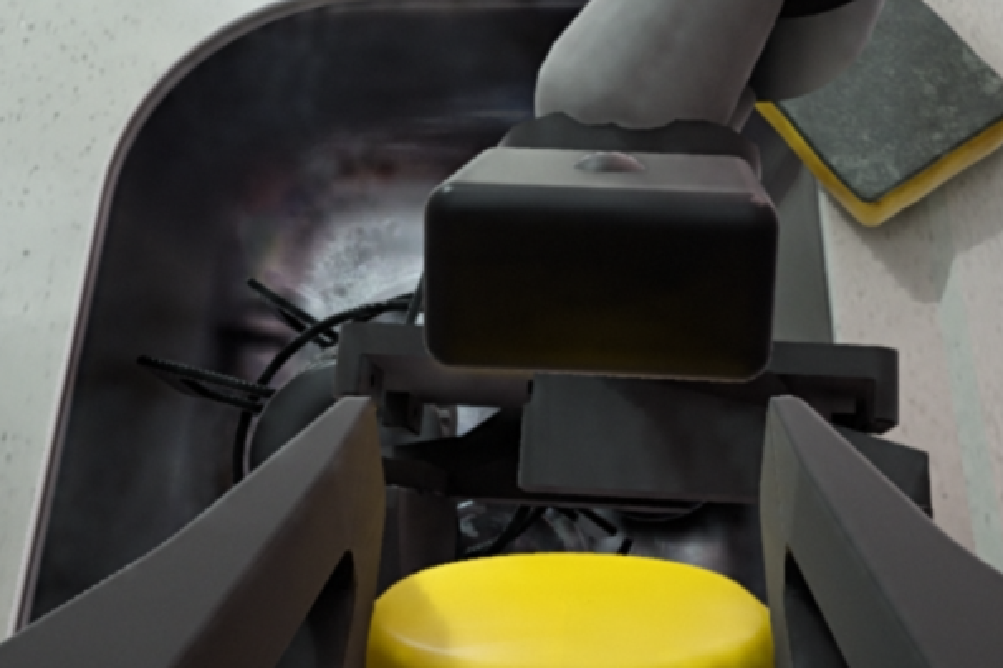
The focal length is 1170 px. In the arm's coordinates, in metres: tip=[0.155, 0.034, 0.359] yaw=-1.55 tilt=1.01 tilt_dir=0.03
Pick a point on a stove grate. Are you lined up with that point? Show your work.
Stove grate: pixel (191, 377)
Going straight down, the gripper lands: below the picture
Gap right in the picture ≈ -0.170 m
Gap up in the picture ≈ 0.130 m
Picture right, in the arm's axes = (cos(yaw), sin(yaw)) = (cos(-1.55), sin(-1.55)) = (0.021, -1.000)
Picture up, in the arm's axes = (-sin(yaw), cos(yaw)) = (1.000, 0.021)
Move = gap right · picture right + gap up · picture up = -0.170 · (0.021, -1.000) + 0.130 · (1.000, 0.021) = (0.126, 0.173) m
New position = tip + move = (0.155, 0.034) + (0.126, 0.173) = (0.281, 0.207) m
Length of the move = √(0.126² + 0.173²) = 0.214 m
Lined up (within 0.02 m)? 0.214 ≥ 0.02, so no
